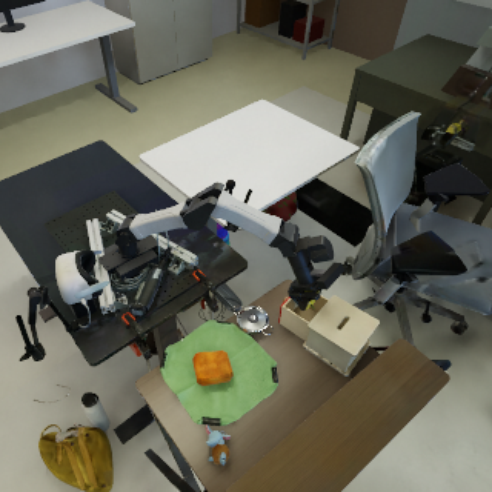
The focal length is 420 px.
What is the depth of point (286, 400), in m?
1.154
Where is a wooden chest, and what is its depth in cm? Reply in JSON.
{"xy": [340, 346], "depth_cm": 113.7}
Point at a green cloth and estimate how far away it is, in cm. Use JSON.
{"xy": [202, 400], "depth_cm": 116.1}
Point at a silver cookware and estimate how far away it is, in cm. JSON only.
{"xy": [254, 315], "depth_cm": 130.0}
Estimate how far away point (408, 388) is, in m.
1.035
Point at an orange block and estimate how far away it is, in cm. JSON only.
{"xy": [220, 366], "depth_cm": 117.6}
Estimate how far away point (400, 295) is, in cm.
201.0
